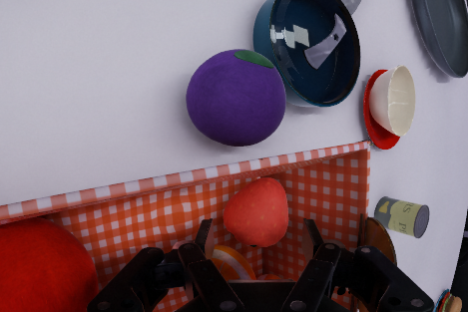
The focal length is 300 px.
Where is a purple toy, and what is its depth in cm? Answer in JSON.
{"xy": [246, 96], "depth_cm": 16.8}
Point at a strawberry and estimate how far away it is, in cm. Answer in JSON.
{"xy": [265, 220], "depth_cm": 19.2}
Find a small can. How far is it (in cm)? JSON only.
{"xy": [402, 213], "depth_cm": 33.0}
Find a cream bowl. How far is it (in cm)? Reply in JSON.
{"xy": [392, 93], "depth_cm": 33.8}
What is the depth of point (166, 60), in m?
0.196
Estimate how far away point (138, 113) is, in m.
0.191
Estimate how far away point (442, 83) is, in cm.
46.0
